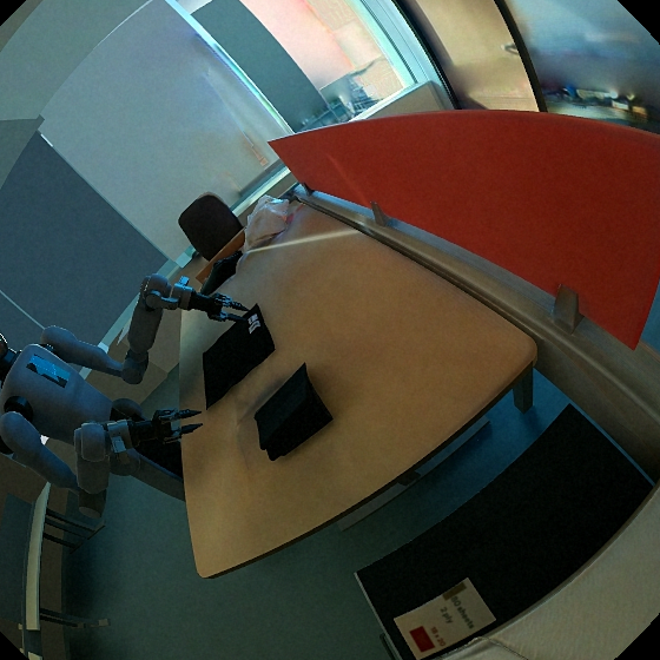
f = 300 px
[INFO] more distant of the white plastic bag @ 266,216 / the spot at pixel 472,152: the white plastic bag @ 266,216
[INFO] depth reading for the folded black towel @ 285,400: 657 millimeters
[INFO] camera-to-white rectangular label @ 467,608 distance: 353 millimeters
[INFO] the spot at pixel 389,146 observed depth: 509 millimeters
